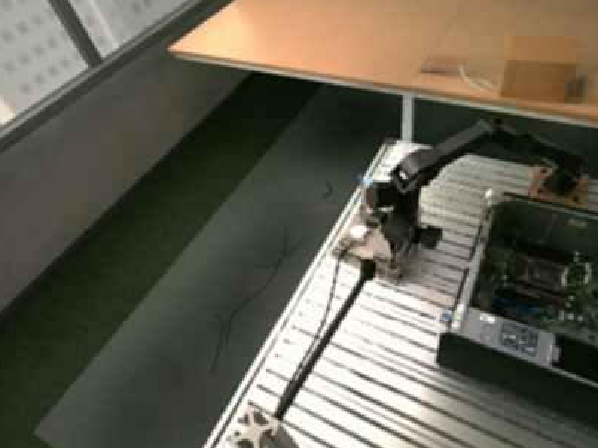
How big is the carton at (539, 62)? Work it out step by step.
Physical size ≈ 24.3 cm
Edges: (536, 99), (542, 37)
Size in pixels = √((542 − 536)² + (99 − 37)²) = 62 px
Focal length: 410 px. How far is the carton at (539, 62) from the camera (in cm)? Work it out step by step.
Depth = focal length × physical size / size in pixels = 410 × 24.3 / 62 = 160.7 cm
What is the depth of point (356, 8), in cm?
243.7
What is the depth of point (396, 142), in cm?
145.9
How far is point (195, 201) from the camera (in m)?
2.60
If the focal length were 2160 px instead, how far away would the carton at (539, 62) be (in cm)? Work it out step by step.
Depth = focal length × physical size / size in pixels = 2160 × 24.3 / 62 = 846.6 cm
